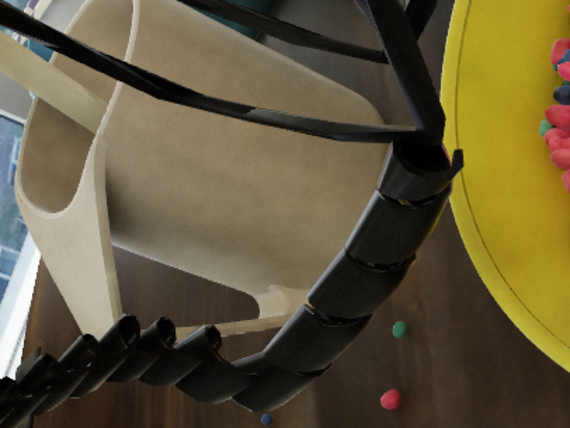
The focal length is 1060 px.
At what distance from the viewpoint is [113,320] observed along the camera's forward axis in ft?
1.010

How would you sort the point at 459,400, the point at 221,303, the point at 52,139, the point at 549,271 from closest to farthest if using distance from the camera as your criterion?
1. the point at 549,271
2. the point at 459,400
3. the point at 52,139
4. the point at 221,303

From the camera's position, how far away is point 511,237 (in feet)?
0.689

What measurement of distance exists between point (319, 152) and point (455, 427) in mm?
94

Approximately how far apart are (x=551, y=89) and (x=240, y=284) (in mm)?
143

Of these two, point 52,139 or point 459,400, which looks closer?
point 459,400

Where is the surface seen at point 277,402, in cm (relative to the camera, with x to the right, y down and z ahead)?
(-0.2, 3.7, 20.7)

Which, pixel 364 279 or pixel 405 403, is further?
pixel 405 403

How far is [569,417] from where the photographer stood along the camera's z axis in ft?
0.851

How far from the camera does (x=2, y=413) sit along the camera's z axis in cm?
17.8

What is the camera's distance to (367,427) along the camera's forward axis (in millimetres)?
319

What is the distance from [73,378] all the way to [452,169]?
7.7 centimetres

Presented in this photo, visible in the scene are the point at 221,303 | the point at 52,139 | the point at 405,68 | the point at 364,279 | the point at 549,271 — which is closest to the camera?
the point at 405,68

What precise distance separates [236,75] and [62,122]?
0.259 ft

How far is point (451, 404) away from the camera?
29.4 cm

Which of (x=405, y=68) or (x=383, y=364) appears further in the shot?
(x=383, y=364)

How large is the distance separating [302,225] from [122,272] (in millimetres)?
198

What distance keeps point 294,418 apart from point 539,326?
0.177 meters

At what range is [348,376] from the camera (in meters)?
0.335

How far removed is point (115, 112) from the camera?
29.5cm

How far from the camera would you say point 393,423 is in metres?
0.310

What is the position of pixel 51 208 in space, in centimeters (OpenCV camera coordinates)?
(-7.5, -0.2, 34.0)

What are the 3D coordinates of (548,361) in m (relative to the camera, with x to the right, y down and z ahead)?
(0.066, 0.037, 0.271)
